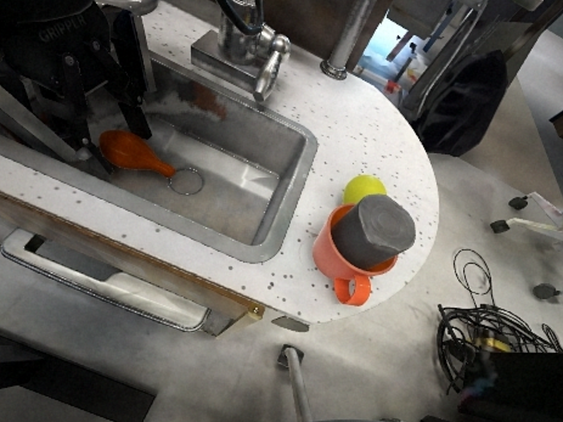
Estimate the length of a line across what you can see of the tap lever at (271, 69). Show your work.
Physical span ≈ 6.5 cm
Opposite edges: (269, 94), (276, 33)
Apparent span = √((276 − 269)² + (94 − 33)²) = 61 px
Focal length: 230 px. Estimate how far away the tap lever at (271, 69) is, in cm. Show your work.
Depth = focal length × physical span ÷ apparent span = 230 × 6.5 ÷ 61 = 24.5 cm
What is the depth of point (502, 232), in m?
1.225
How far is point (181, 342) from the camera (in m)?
0.626
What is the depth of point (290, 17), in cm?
32.4
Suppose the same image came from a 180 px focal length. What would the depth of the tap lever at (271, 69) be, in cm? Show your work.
Depth = focal length × physical span ÷ apparent span = 180 × 6.5 ÷ 61 = 19.2 cm
